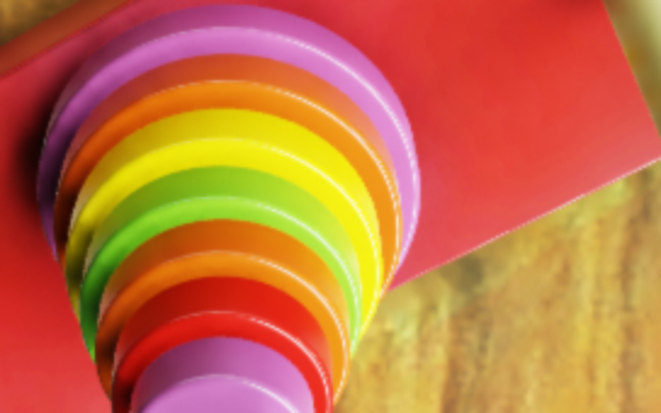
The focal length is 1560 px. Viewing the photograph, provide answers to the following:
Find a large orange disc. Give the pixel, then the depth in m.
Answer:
(198, 88), 0.193 m

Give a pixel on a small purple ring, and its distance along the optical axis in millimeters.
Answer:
(246, 380), 164 millimeters

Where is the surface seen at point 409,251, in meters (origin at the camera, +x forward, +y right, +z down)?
(0.227, 0.011, 0.007)

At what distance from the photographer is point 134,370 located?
0.172 meters

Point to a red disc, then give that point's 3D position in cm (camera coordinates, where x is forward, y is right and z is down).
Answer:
[185,321], at (16.9, -1.6, 1.3)

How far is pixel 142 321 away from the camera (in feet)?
0.568

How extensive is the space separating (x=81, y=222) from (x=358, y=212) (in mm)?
34

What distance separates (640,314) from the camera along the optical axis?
0.821 ft

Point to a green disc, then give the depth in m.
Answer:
(212, 200), 0.181 m

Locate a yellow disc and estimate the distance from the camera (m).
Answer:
(302, 154), 0.189 m

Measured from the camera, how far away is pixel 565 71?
21.3cm

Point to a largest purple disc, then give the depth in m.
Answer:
[159, 44], 0.199 m

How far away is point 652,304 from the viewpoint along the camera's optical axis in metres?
0.249

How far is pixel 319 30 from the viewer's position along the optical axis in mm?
205

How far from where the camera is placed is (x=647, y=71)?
0.177 m

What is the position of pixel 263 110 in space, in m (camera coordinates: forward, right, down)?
(0.194, -0.008, -0.012)

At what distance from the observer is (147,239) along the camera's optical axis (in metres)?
0.183
